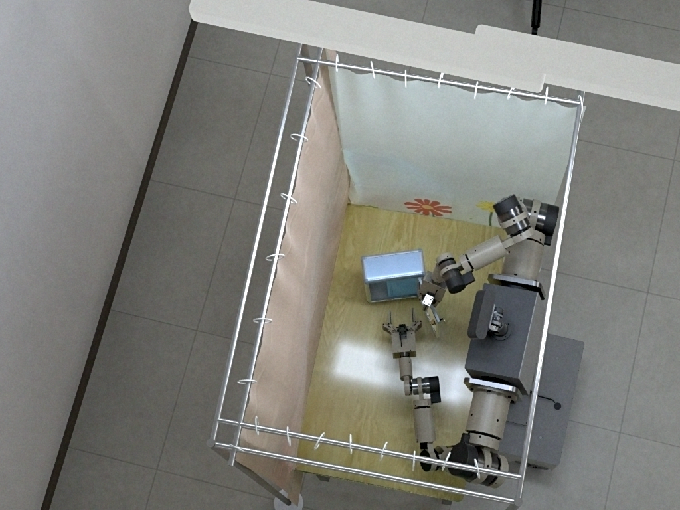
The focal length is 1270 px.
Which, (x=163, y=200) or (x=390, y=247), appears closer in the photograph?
(x=390, y=247)

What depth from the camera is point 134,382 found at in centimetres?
534.9

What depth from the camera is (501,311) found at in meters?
3.90

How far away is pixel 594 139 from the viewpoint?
5.51 meters

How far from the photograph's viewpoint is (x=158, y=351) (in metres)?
5.38

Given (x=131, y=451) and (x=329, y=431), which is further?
(x=131, y=451)

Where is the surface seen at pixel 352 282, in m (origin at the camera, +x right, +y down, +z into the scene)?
(0.047, 0.100, 4.630)

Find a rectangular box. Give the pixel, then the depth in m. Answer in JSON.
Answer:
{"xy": [395, 265], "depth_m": 4.342}

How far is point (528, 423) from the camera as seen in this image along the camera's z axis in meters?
3.23

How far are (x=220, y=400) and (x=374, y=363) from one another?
1.32 metres

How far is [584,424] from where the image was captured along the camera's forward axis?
5188mm

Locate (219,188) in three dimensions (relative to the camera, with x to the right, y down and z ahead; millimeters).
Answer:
(-525, -291, 5554)

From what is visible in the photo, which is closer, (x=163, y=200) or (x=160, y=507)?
(x=160, y=507)

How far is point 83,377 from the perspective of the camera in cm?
528.5

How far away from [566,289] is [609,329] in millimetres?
246

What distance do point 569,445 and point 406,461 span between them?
3.295 feet

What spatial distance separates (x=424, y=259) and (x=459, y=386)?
0.48 metres

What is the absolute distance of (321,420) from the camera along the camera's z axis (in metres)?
4.50
